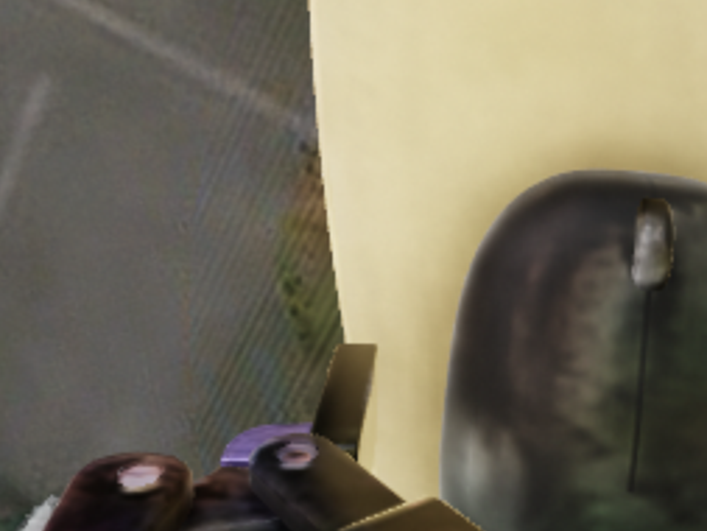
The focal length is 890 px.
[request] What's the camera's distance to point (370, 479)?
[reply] 108 mm
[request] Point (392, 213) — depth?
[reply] 167 mm
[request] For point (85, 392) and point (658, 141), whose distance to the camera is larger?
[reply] point (85, 392)
